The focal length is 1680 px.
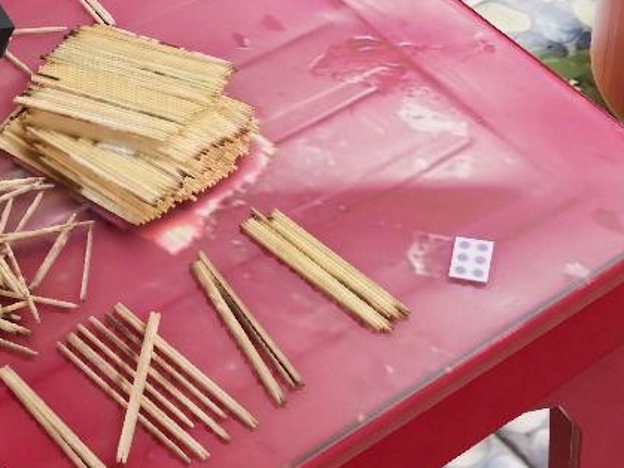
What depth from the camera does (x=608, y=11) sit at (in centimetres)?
129.4

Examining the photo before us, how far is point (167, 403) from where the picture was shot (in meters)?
0.501

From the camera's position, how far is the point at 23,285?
52.1 centimetres

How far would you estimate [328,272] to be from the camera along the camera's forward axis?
54.3 cm

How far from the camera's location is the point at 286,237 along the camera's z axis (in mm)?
551

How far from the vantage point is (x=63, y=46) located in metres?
0.589

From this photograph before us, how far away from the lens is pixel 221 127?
1.865 feet

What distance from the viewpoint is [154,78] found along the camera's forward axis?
22.76 inches

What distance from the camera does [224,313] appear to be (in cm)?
52.6

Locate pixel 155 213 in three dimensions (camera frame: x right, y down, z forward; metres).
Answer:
(-0.051, -0.007, 0.552)
